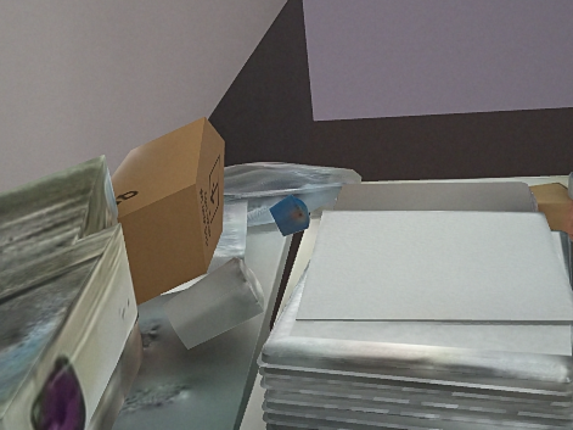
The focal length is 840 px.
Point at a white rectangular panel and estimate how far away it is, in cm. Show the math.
Pixel: (368, 284)
Edges: (309, 266), (563, 266)
Apparent size = 563 − 309 = 254 px
Actual size ≈ 19.4 cm
Distance from the camera = focal length × actual size ÷ apparent size = 840 × 19.4 ÷ 254 = 64.2 cm
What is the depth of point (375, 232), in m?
0.712
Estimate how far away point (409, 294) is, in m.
0.610
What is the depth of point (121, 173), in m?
0.752
